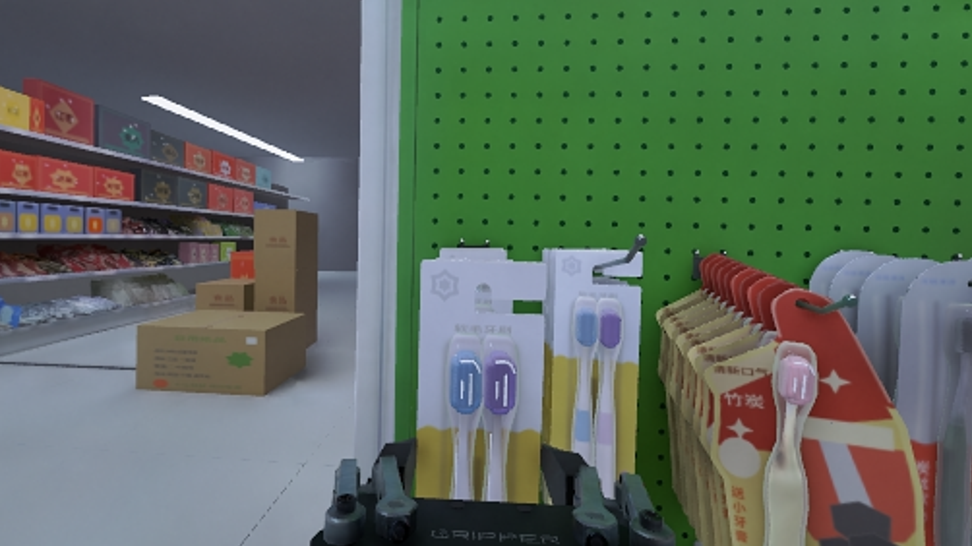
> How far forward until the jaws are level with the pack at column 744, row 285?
Counting only the direction the gripper points, the pack at column 744, row 285 is ahead of the jaw tips by 76 mm.
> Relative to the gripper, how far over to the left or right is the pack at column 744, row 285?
The lateral move that lines the hand up with the pack at column 744, row 285 is 202 mm right.
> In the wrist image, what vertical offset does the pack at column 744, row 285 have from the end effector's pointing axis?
On the wrist cam picture, the pack at column 744, row 285 is away from where the fingers aim, vertically, by 88 mm up.
